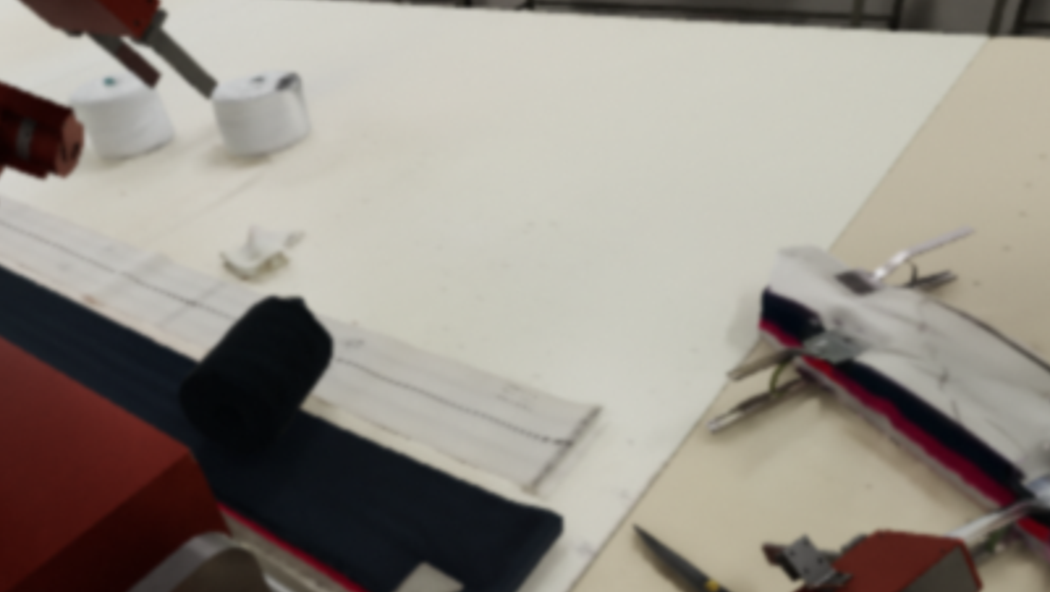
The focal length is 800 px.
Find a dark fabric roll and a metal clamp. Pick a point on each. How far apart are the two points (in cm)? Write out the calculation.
Dark fabric roll: pixel (263, 402), depth ≈ 91.7 cm
Metal clamp: pixel (420, 588), depth ≈ 80.6 cm
Difference in the image plane ≈ 25.9 cm
Depth difference = 91.7 − 80.6 = 11.1 cm
Distance = √(difference in the image plane² + depth difference²) = √(25.9² + 11.1²) = 28.2 cm
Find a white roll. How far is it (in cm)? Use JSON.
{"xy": [134, 124], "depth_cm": 188.0}
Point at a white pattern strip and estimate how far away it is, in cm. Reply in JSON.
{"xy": [477, 423], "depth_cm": 100.8}
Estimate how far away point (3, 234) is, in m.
1.69
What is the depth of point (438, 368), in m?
1.10
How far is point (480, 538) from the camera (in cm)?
83.4
